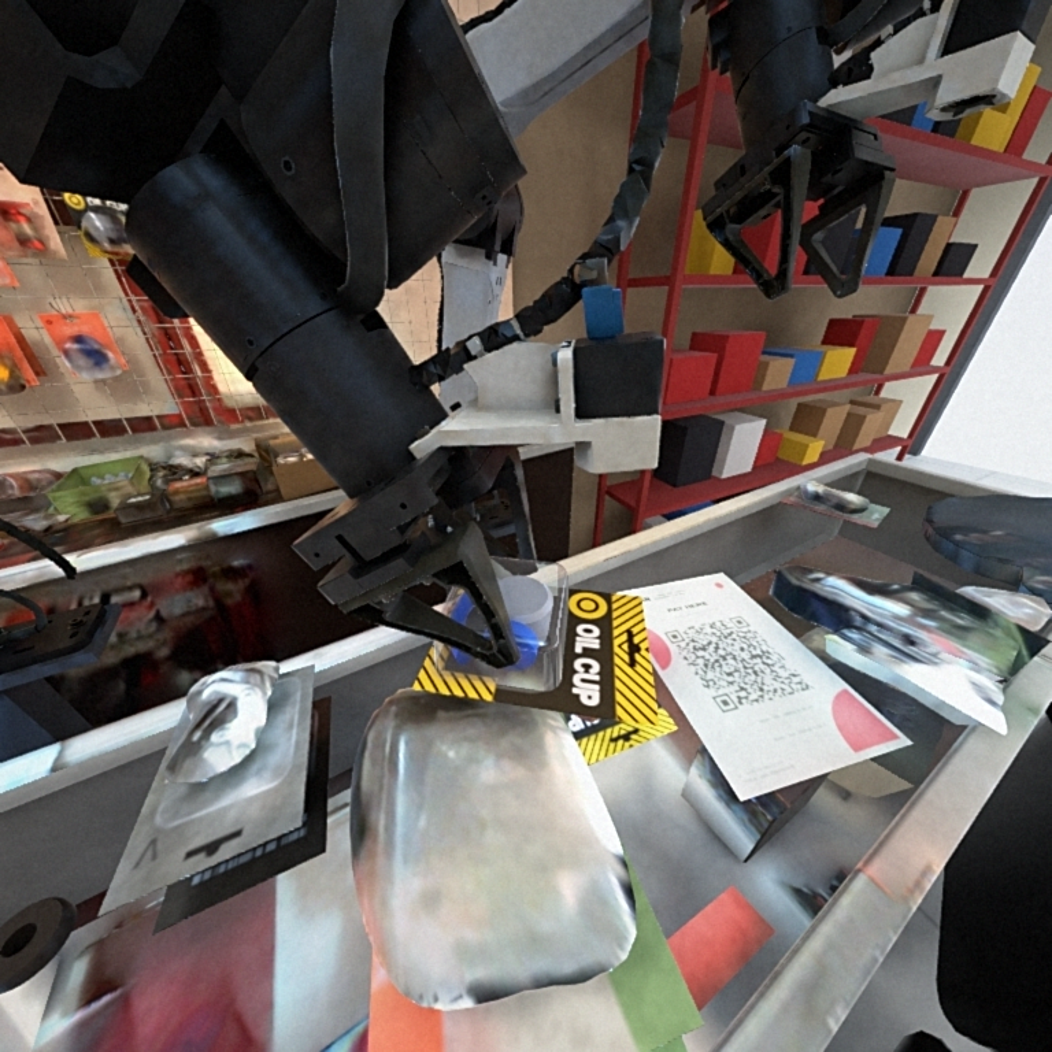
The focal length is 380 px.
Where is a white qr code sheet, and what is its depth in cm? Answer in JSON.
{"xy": [763, 686], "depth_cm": 34.0}
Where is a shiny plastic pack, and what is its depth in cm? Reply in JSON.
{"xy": [966, 626], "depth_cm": 33.1}
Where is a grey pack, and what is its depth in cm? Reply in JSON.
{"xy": [225, 728], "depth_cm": 24.0}
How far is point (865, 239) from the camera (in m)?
0.293
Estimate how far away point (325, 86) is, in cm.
9.1
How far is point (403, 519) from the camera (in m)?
0.127
